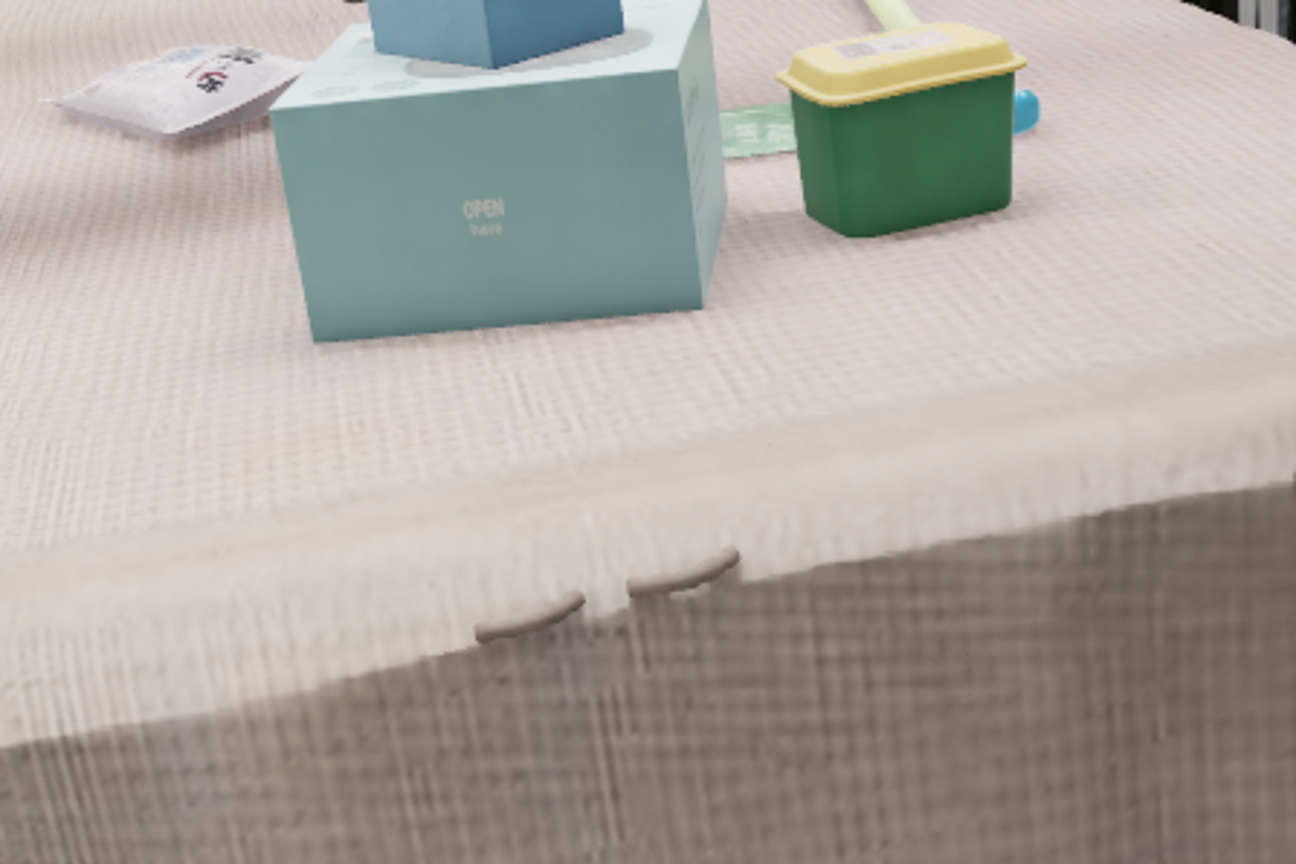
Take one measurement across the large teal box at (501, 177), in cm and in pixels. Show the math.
Real span ≈ 9.9 cm
Edge pixels: (490, 69), (517, 324)
Span in pixels = sqrt((517 - 490)^2 + (324 - 69)^2) = 256 px
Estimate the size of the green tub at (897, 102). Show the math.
Real span ≈ 9.4 cm
Edge pixels: (797, 151), (1014, 107)
Span in pixels = sqrt((1014 - 797)^2 + (151 - 107)^2) = 221 px
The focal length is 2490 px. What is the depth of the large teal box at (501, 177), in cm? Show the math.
Distance from the camera = focal length * real span / span in pixels = 2490 * 9.9 / 256 = 96.3 cm
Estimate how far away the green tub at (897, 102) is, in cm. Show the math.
Distance from the camera = focal length * real span / span in pixels = 2490 * 9.4 / 221 = 105.9 cm
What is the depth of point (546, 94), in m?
0.962
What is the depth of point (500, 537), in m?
0.813
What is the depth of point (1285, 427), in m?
0.829
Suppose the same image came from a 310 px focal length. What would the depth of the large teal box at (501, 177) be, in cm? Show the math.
Distance from the camera = focal length * real span / span in pixels = 310 * 9.9 / 256 = 12.0 cm
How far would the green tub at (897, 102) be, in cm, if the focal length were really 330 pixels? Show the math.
Distance from the camera = focal length * real span / span in pixels = 330 * 9.4 / 221 = 14.0 cm
